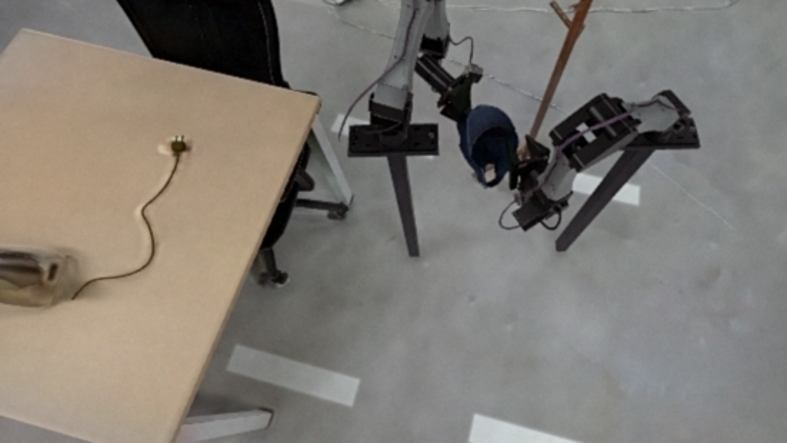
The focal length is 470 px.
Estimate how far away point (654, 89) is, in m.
2.366
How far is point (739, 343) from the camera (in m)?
1.891
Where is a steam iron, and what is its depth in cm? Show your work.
Location: (26, 276)
Endpoints: (34, 249), (34, 306)
Size in the image = 306 − 249 = 57 px
Physical size ≈ 13.7 cm
Depth = focal length × physical size ÷ size in the image = 470 × 13.7 ÷ 57 = 113.0 cm
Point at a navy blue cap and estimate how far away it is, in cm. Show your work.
Location: (484, 133)
Endpoints: (463, 157), (515, 131)
Size in the image = √((515 − 463)² + (157 − 131)²) = 58 px
Physical size ≈ 14.7 cm
Depth = focal length × physical size ÷ size in the image = 470 × 14.7 ÷ 58 = 119.1 cm
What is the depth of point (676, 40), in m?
2.493
